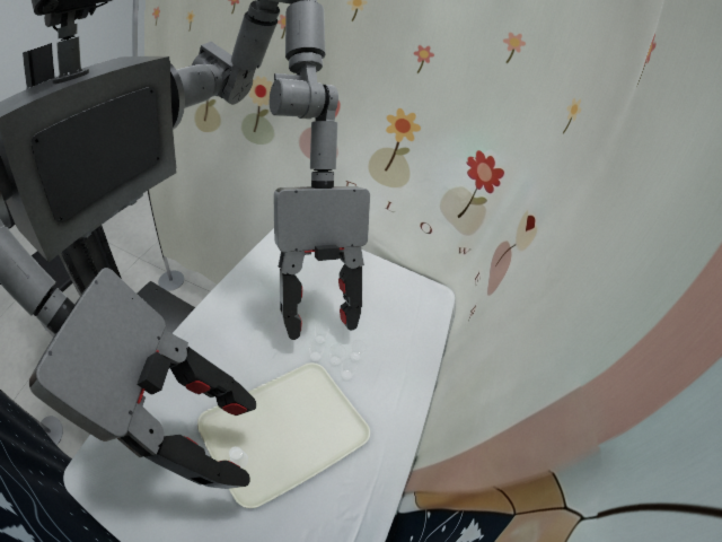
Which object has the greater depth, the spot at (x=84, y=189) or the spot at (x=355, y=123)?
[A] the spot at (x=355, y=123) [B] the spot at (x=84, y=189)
A
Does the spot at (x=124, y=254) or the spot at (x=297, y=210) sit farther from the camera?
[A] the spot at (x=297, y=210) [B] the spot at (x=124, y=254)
B
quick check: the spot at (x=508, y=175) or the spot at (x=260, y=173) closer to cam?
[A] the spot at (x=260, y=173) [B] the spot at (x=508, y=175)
B
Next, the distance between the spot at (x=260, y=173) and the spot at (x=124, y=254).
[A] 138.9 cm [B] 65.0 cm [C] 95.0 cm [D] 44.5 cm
A
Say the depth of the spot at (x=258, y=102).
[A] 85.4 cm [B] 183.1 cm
A
